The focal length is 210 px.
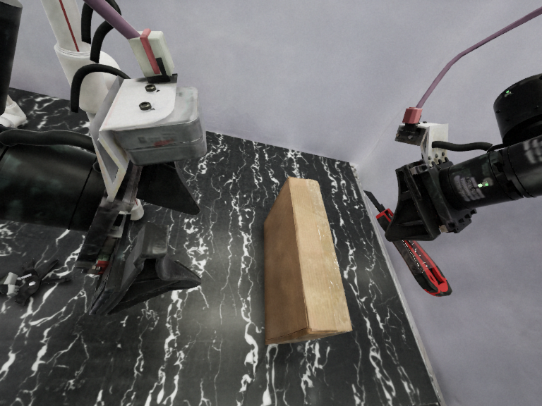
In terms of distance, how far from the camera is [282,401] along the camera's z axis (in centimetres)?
34.5

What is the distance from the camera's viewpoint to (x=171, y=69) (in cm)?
12.0

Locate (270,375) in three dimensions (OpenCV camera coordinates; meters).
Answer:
(-0.001, 0.301, 0.361)

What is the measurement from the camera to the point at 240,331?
387 millimetres

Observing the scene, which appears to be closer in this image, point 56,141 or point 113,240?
point 56,141

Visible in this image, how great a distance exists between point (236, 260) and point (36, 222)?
363 millimetres

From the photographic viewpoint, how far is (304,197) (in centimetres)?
38.2

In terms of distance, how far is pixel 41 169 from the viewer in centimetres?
11.9

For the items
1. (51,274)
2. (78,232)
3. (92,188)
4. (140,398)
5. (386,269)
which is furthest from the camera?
(386,269)

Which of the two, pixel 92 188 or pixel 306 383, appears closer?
pixel 92 188

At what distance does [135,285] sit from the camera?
0.527 ft

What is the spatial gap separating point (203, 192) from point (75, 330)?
346mm

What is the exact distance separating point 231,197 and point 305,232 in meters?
0.292

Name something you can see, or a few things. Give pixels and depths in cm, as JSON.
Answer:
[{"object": "brown box", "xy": [300, 290], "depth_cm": 28.4}]

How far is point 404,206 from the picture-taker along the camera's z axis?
0.977 feet

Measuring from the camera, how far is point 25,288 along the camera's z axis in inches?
13.40

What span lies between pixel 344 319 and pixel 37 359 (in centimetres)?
44.1

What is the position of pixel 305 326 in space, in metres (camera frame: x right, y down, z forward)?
(0.043, 0.154, 0.258)
